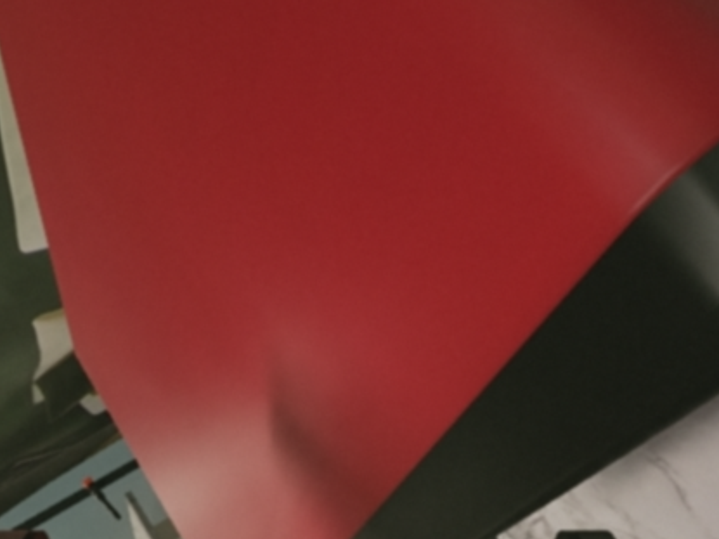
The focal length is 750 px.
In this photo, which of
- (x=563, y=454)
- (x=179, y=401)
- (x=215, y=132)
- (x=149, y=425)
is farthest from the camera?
(x=149, y=425)

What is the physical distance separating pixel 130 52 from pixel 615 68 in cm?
9.1

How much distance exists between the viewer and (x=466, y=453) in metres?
0.085

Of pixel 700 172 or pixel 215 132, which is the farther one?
pixel 215 132

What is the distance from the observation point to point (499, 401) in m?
0.076

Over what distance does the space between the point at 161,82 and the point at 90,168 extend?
0.226 feet

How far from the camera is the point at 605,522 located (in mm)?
395

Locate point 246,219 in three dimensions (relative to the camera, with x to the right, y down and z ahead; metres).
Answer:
(-0.017, -0.008, 0.112)

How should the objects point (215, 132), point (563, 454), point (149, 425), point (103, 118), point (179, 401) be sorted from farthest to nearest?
point (149, 425) → point (179, 401) → point (103, 118) → point (215, 132) → point (563, 454)

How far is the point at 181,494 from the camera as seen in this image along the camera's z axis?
0.274 meters

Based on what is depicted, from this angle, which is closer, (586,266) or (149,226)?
(586,266)

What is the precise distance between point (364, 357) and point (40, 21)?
11.2cm

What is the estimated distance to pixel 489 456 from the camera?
0.082 m

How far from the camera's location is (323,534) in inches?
5.78

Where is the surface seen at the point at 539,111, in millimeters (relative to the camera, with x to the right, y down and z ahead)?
(13, -12, 58)

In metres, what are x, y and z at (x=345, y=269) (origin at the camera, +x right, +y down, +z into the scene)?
(-0.002, 0.000, 0.093)

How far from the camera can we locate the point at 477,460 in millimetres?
84

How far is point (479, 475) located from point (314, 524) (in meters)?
0.073

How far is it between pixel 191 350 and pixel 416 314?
0.327 feet

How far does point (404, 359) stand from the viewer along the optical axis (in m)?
0.090

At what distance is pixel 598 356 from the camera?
0.062 m

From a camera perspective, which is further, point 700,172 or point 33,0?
point 33,0

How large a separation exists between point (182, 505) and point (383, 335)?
218 mm
